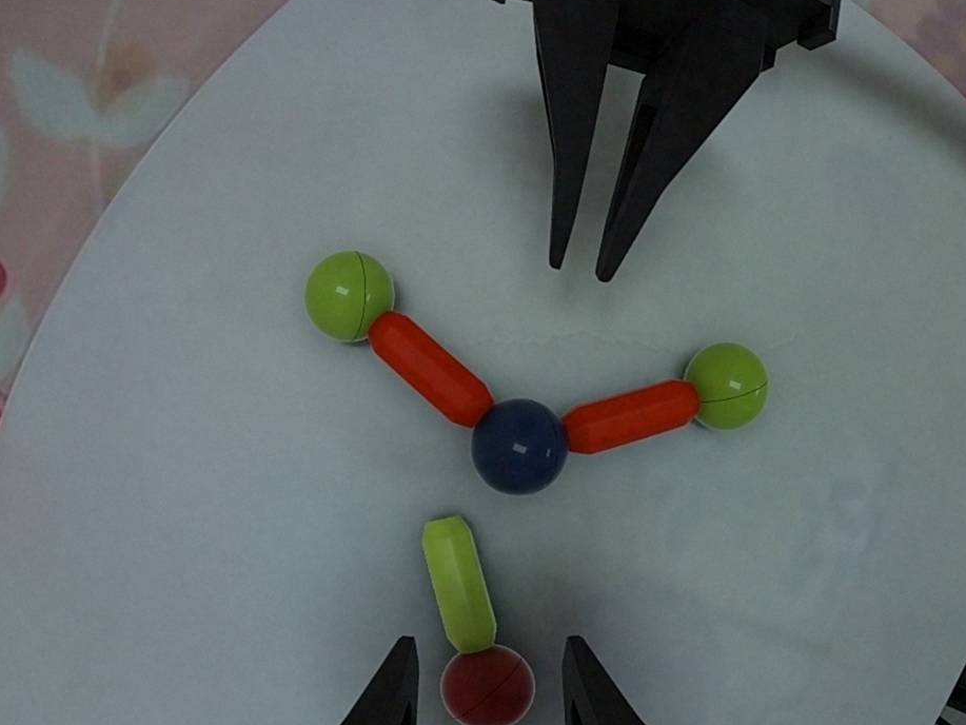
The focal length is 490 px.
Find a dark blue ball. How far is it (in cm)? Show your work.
Location: (501, 438)
Endpoints: (484, 482), (555, 412)
Span in pixels = √((555 − 484)² + (482 − 412)²) = 100 px
Actual span ≈ 3.3 cm
Distance = focal length × actual span / span in pixels = 490 × 3.3 / 100 = 16.2 cm
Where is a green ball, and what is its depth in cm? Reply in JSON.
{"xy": [351, 295], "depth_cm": 16.2}
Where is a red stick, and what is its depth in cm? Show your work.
Location: (461, 402)
Endpoints: (374, 320), (483, 416)
Span in pixels = √((483 − 374)² + (416 − 320)²) = 145 px
Actual span ≈ 5.1 cm
Distance = focal length × actual span / span in pixels = 490 × 5.1 / 145 = 17.2 cm
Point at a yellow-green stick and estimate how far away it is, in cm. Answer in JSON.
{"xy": [471, 620], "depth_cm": 15.2}
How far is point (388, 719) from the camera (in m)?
0.07
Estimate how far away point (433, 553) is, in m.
0.16
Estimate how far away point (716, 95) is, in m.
0.10
